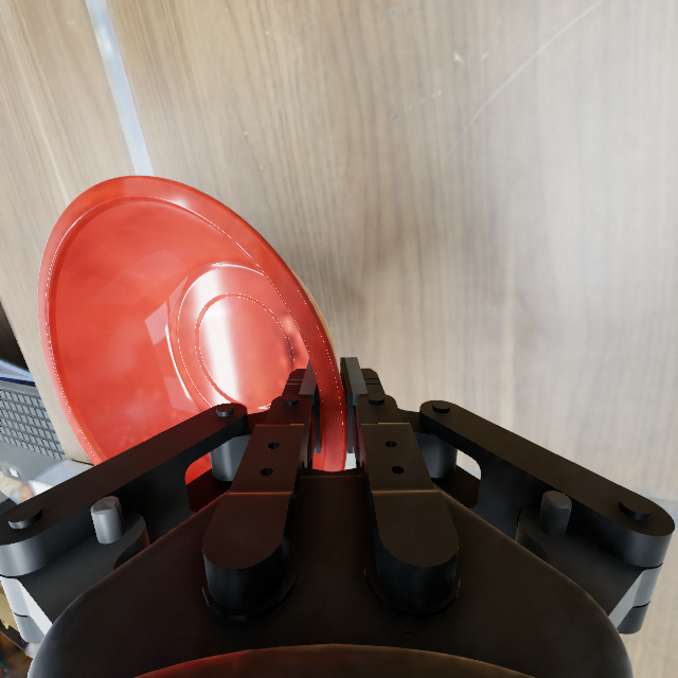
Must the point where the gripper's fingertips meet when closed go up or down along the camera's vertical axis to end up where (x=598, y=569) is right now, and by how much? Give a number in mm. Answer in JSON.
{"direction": "down", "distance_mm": 23}

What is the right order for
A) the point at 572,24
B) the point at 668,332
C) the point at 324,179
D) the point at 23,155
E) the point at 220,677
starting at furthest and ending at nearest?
the point at 23,155, the point at 324,179, the point at 668,332, the point at 572,24, the point at 220,677

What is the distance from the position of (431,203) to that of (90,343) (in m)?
0.196

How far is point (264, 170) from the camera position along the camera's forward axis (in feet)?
0.801

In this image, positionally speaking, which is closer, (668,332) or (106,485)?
(106,485)

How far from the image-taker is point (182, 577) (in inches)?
2.37

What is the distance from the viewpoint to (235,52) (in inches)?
8.91

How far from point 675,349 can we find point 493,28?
0.177 m

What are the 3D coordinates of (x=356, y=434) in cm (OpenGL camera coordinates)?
(0.5, -2.9, -11.6)

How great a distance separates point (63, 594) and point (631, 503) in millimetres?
103

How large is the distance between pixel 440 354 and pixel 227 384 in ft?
0.423

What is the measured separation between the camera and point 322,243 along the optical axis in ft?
0.803

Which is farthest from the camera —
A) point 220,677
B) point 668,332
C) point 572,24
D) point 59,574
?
point 668,332

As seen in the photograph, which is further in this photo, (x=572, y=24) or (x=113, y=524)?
(x=572, y=24)

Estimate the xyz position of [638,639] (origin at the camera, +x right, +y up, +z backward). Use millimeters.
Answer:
(196, -197, -249)

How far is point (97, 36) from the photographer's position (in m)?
0.260

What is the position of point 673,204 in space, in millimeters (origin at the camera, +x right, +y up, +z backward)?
(150, 60, -171)

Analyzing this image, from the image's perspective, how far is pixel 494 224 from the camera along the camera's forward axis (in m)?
0.202

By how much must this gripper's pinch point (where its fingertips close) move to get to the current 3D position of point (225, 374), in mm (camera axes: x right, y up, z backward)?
(-61, -1, -56)

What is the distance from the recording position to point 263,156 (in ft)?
0.791

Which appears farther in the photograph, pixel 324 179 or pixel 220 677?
pixel 324 179

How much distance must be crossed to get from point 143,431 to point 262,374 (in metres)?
0.077

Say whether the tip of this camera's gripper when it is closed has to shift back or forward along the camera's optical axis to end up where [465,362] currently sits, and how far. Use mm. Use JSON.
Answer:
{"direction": "forward", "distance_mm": 80}

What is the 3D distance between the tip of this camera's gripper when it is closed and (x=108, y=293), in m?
0.127

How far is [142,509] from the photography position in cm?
8.4

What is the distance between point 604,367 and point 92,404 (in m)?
0.272

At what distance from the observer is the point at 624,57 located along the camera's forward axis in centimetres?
16.1
